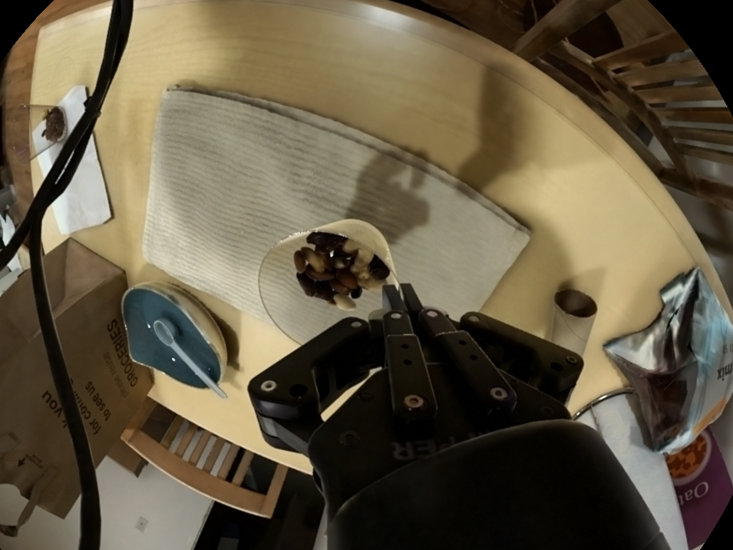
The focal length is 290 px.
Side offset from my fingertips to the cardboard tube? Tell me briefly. 16.6 cm to the right.
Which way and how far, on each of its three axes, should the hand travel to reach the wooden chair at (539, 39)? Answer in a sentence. It's 24.3 cm to the right, 30.5 cm up and 20.0 cm forward.
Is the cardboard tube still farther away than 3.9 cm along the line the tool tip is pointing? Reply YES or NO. NO
